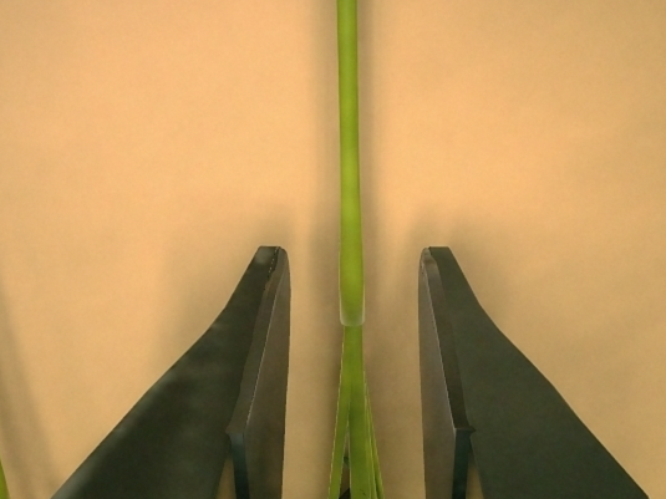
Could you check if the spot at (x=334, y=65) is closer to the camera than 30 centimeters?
yes
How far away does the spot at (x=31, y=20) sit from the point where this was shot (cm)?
17.2
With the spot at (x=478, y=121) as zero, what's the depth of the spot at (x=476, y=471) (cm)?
-6.7
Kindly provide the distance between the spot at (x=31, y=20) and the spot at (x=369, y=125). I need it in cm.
7.2
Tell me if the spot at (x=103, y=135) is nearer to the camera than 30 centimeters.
yes
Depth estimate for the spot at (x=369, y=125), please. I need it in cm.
18.1
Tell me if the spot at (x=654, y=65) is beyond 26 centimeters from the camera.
no
